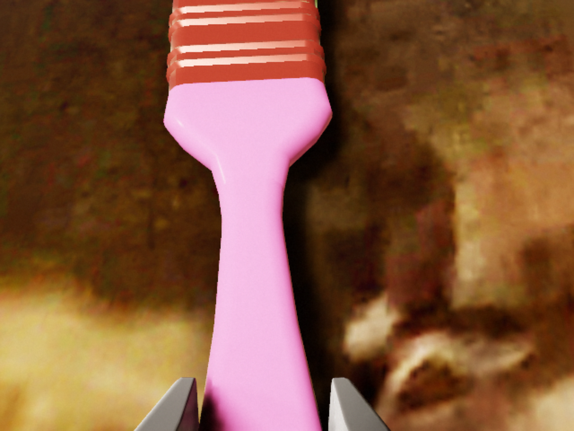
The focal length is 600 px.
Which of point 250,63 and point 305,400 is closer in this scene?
point 305,400

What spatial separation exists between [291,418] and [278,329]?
0.053ft

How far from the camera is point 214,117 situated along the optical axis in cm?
13.6

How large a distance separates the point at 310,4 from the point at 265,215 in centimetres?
6.2

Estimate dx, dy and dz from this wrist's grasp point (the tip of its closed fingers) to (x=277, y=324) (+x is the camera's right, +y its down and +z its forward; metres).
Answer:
(0.002, -0.014, 0.003)

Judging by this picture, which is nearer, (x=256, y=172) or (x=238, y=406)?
(x=238, y=406)

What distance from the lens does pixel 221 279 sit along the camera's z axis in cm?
11.9

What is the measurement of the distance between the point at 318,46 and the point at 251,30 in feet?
0.056

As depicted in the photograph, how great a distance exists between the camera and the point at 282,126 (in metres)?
0.135

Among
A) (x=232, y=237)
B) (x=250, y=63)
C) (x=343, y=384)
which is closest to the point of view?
(x=343, y=384)

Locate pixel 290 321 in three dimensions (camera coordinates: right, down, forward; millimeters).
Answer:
(1, 20, 114)

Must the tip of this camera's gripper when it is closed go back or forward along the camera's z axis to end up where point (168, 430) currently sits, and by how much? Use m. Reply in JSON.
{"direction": "back", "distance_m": 0.025}

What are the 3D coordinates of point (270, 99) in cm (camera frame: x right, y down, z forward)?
(-0.4, -2.7, 13.8)

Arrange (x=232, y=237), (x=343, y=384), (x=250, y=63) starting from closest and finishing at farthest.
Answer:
(x=343, y=384) < (x=232, y=237) < (x=250, y=63)

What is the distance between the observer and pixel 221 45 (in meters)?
0.146

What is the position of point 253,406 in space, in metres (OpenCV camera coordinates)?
(-0.006, 0.033, 0.105)

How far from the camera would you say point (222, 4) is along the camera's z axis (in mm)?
153

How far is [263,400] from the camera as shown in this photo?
0.347 ft

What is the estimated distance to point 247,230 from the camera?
0.123 m

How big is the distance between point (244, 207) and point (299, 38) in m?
0.049

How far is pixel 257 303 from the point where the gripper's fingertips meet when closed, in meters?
0.018

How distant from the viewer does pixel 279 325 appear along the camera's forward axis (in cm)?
11.3

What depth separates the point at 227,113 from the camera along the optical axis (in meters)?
0.136

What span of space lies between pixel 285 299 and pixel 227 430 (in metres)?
0.026

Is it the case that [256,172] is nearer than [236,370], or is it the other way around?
[236,370]
